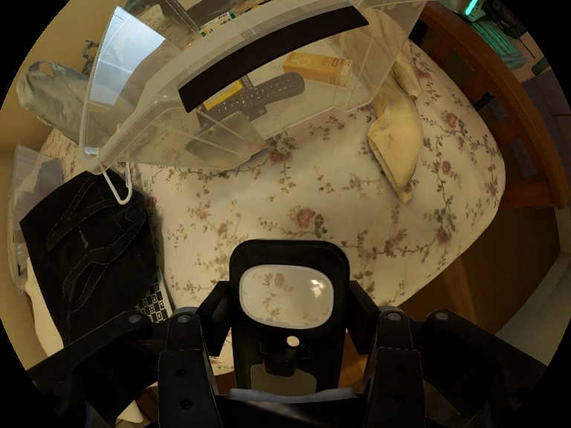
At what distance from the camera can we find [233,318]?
0.313 feet

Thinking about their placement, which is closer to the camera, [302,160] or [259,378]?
[259,378]

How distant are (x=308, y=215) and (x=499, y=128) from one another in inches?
18.50

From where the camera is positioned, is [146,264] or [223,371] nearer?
[146,264]

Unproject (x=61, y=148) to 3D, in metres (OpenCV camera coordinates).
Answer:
(-1.128, -0.327, 0.575)

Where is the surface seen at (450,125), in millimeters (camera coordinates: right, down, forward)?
(319, -171, 289)

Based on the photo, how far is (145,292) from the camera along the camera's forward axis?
327 mm

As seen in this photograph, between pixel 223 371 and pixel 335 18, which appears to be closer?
pixel 335 18

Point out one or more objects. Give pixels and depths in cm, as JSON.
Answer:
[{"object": "black rectangular slab", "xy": [309, 279], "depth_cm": 8.6}, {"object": "cream cloth", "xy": [398, 125], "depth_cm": 26.6}, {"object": "white hanger", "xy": [108, 178], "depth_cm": 37.6}]

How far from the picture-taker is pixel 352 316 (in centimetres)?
8.5

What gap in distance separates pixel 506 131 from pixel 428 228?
30.3 cm

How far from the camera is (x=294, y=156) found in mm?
351

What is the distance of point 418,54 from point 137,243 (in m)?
0.72

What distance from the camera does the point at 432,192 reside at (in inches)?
11.65

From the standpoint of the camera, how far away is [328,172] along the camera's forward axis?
333 millimetres

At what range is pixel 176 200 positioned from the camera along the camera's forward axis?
39.5cm

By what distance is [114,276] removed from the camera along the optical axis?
286 mm

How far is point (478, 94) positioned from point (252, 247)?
53.4 cm
